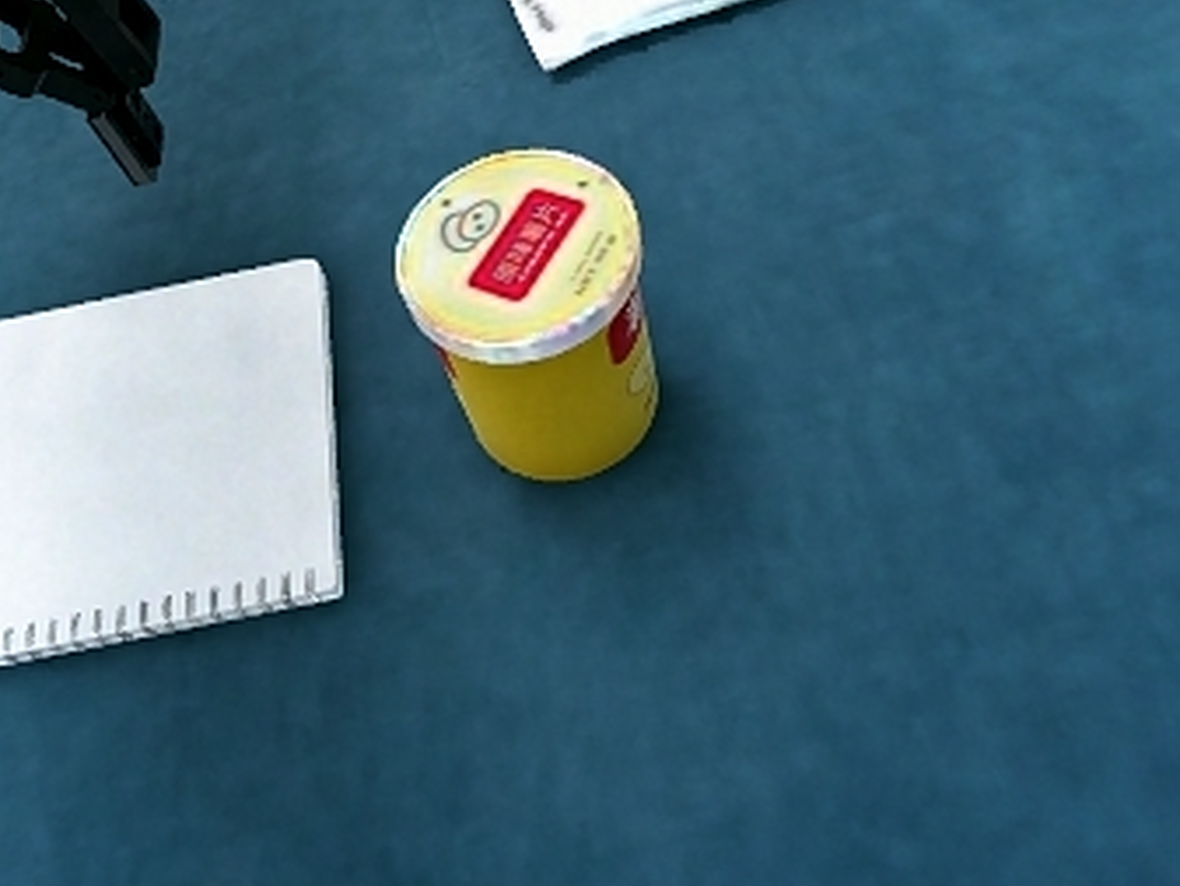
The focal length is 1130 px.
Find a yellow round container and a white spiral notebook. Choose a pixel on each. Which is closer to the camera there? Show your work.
Yellow round container: pixel (565, 428), depth: about 35.0 cm
White spiral notebook: pixel (152, 397), depth: about 43.0 cm
Compare the depths: 35.0 < 43.0
Closer: yellow round container
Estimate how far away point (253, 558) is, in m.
0.382
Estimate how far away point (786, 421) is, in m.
0.370
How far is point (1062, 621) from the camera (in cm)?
31.7
